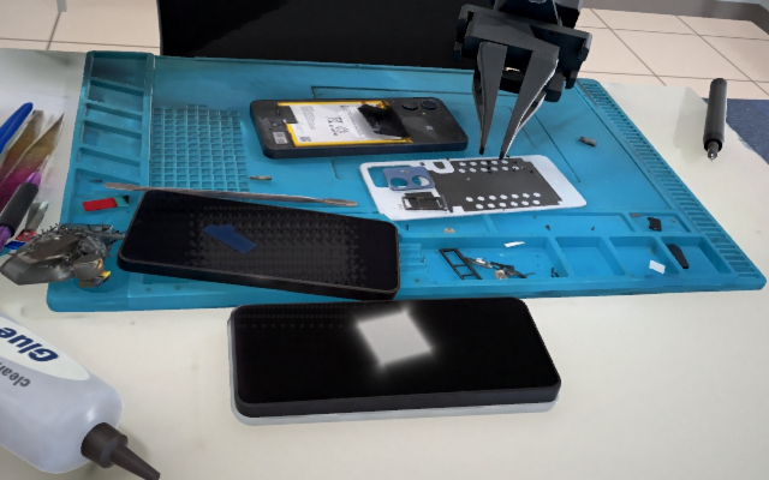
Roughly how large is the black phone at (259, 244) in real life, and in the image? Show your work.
Physical span ≈ 16.3 cm
Edges: (127, 228), (400, 262)
Span in pixels = √((400 - 127)² + (262 - 228)²) = 275 px
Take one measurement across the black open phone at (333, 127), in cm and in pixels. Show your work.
Physical span ≈ 16.7 cm
Edges: (254, 129), (459, 124)
Span in pixels = √((459 - 254)² + (129 - 124)²) = 205 px
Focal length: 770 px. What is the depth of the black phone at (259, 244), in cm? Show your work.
Depth = focal length · physical span / span in pixels = 770 · 16.3 / 275 = 45.6 cm
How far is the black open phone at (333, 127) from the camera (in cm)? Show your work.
Depth = focal length · physical span / span in pixels = 770 · 16.7 / 205 = 62.7 cm
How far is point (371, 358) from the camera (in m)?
0.406
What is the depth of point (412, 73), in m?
0.710
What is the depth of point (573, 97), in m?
0.721
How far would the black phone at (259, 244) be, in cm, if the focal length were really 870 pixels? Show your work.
Depth = focal length · physical span / span in pixels = 870 · 16.3 / 275 = 51.6 cm
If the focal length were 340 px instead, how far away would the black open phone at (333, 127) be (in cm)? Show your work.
Depth = focal length · physical span / span in pixels = 340 · 16.7 / 205 = 27.7 cm
